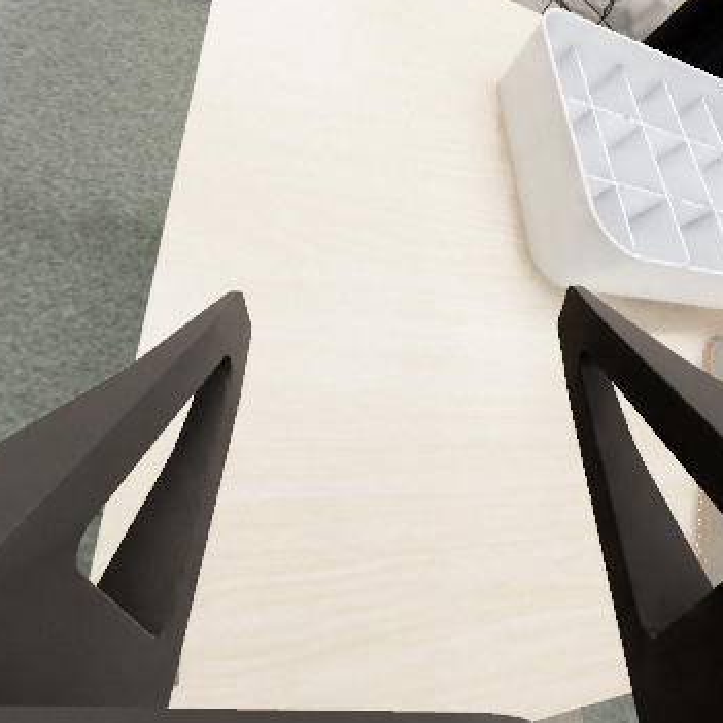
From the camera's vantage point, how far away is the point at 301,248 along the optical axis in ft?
0.971

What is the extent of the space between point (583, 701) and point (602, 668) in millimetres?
21

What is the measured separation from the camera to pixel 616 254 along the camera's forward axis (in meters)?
0.294

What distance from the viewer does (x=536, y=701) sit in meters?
0.300

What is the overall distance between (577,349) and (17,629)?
3.81 inches

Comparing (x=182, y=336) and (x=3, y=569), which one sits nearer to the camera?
(x=3, y=569)

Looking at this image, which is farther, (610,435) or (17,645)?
(610,435)

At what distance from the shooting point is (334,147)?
12.53 inches

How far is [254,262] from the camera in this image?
0.283m

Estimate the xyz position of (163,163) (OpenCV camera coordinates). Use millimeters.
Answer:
(-377, -394, 878)

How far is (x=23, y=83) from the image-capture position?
811mm

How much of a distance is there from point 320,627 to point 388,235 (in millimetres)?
217

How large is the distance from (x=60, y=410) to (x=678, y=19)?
1.757m

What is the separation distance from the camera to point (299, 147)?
308 mm

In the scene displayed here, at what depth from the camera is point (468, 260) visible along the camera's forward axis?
342 millimetres

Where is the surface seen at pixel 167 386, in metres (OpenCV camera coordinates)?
(-0.031, 0.001, 0.085)
